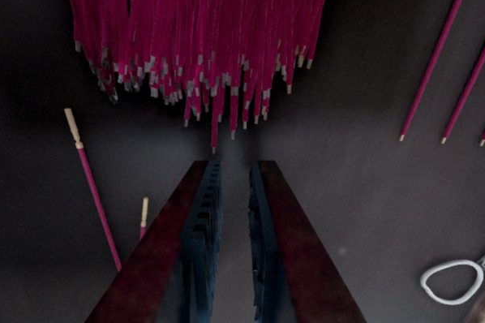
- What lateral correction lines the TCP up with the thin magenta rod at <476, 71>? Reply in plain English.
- Roughly 10.1 centimeters to the right for the thin magenta rod at <476, 71>.
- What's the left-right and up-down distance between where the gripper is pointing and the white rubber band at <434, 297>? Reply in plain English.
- Needs 13.5 centimeters to the right and 9.9 centimeters down to point at the white rubber band at <434, 297>.
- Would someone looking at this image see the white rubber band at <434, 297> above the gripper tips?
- No.
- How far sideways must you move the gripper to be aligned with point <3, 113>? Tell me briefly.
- About 9.0 centimeters to the left.
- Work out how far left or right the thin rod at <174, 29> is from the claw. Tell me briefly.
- Something like 1.9 centimeters to the left.
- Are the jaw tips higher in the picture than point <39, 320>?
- Yes.
